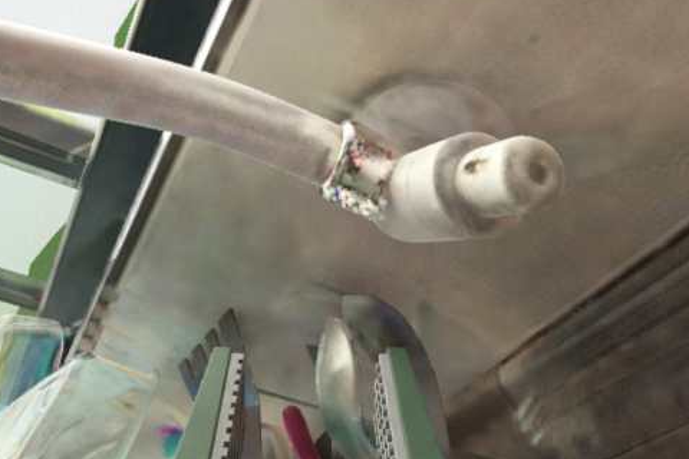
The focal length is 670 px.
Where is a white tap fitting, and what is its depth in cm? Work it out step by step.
Pixel: (518, 182)
Opposite edges: (455, 183), (563, 169)
Size in the image = sqrt((563 - 455)^2 + (183 - 169)^2) = 109 px
Actual size ≈ 2.6 cm
Depth = focal length * actual size / size in the image = 670 * 2.6 / 109 = 16.0 cm
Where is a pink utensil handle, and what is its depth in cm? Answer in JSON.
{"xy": [297, 423], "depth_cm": 30.9}
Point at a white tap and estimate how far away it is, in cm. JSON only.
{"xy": [378, 184], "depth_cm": 19.6}
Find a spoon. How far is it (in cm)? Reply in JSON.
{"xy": [332, 372], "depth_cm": 24.7}
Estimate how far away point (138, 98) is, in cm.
17.8
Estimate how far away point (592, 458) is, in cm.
30.8
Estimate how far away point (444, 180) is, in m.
0.167
